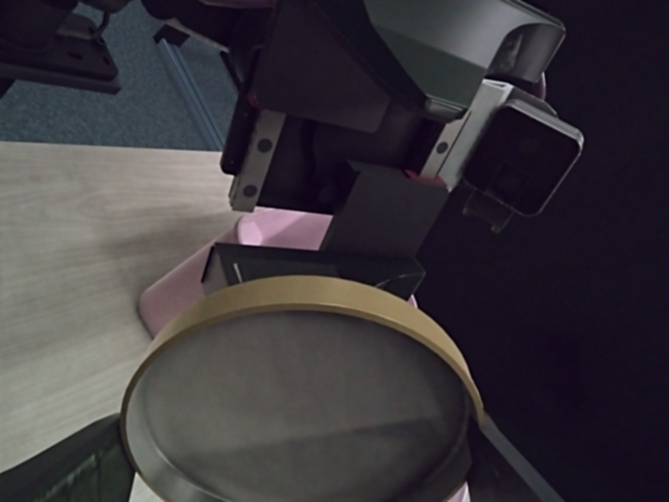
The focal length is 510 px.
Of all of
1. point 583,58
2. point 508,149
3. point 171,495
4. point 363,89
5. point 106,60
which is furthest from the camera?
point 583,58

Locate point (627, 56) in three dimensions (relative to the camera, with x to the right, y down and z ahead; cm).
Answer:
(74.0, -49.2, 127.9)

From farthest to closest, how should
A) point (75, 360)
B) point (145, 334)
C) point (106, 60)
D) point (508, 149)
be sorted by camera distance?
point (106, 60) > point (145, 334) > point (75, 360) > point (508, 149)

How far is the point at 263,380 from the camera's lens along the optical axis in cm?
9.9

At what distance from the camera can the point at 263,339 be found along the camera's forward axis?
0.093m

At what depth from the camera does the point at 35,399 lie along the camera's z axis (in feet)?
1.049

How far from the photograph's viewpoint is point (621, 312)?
141.8 cm

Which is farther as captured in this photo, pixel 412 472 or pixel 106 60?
pixel 106 60

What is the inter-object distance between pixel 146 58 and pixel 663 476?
2015 millimetres

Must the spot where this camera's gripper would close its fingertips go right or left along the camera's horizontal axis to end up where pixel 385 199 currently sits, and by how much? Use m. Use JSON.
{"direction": "right", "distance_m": 0.028}

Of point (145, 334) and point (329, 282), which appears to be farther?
point (145, 334)

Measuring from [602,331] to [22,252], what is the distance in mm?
1488

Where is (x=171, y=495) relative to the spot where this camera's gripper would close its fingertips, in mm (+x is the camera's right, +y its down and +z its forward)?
(-29, 6, 1)

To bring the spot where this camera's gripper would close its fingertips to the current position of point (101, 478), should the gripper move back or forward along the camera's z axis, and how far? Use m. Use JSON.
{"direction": "back", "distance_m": 0.017}

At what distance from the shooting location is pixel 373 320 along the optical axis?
8.2cm

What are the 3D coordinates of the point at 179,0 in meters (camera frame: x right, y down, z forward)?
(-0.079, -0.128, 0.259)

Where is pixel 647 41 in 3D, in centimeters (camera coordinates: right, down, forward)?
(77.3, -51.7, 125.1)

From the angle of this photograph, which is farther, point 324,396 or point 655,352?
point 655,352

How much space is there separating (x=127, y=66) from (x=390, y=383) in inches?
68.26

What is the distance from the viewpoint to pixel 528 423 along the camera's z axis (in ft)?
5.267

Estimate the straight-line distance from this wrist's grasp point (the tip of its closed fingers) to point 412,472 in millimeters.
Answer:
25

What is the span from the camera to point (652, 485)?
143.4 cm

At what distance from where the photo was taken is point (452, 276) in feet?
5.411

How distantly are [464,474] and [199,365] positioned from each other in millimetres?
58

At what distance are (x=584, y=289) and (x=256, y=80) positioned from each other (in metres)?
1.483

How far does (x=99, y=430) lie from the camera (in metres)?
0.095

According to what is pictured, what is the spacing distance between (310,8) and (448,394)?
10.4 cm
